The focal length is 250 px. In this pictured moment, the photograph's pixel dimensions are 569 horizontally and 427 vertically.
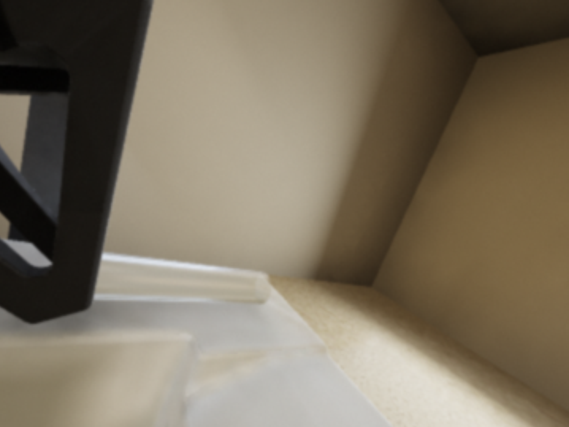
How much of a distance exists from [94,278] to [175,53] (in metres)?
1.685

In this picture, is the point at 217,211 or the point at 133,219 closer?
the point at 133,219

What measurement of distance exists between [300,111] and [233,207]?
832 mm

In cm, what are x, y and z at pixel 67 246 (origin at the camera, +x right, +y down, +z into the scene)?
(-5.3, 0.8, 5.4)

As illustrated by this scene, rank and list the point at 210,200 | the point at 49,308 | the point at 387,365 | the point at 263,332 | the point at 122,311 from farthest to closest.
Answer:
the point at 210,200 > the point at 387,365 > the point at 263,332 > the point at 122,311 > the point at 49,308

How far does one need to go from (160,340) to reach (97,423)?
0.120 feet

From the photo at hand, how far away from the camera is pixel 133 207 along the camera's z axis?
4.726ft

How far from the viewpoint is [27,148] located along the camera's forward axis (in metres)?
0.273

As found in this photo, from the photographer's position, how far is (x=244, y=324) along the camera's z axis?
0.106 metres

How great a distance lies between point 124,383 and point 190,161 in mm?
1630

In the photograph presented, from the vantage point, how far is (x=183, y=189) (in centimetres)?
157.5

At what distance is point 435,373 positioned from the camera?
5.027 feet

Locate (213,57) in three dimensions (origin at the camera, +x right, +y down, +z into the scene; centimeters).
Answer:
(-43.7, -88.8, 149.4)

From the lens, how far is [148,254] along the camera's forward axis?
155.0cm

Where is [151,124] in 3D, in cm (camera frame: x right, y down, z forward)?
(-77.6, -49.8, 139.6)

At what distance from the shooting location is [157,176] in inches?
58.08

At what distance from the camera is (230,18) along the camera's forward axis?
1.497m

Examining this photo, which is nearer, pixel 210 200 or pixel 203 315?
pixel 203 315

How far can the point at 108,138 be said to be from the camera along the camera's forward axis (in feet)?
0.161

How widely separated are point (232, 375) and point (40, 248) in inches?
3.31

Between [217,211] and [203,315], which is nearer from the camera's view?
[203,315]

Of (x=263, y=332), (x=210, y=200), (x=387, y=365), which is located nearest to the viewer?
(x=263, y=332)
